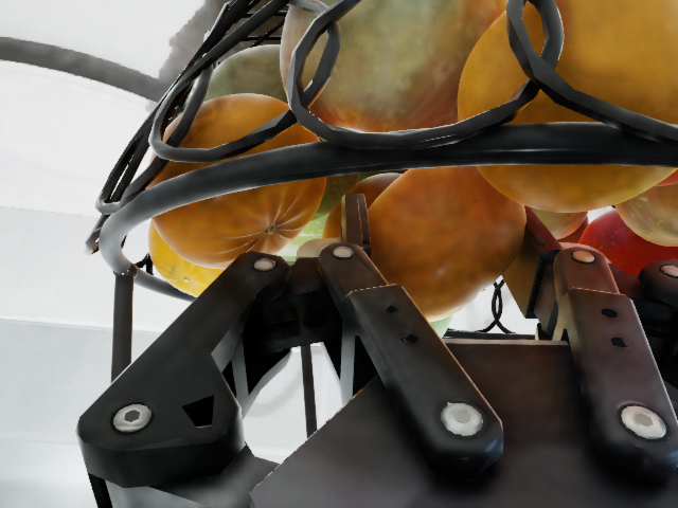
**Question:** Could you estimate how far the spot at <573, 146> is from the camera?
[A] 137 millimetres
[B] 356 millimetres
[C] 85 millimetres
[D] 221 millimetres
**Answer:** C

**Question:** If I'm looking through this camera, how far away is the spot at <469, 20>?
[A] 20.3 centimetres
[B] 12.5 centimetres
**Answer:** B

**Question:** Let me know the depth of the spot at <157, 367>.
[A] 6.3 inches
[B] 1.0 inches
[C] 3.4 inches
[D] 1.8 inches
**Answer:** C

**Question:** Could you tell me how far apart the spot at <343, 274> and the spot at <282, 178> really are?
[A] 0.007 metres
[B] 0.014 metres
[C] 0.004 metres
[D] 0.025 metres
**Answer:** D

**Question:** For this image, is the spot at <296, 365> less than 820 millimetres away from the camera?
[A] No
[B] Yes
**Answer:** B

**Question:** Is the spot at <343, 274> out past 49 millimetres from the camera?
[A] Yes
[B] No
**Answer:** A

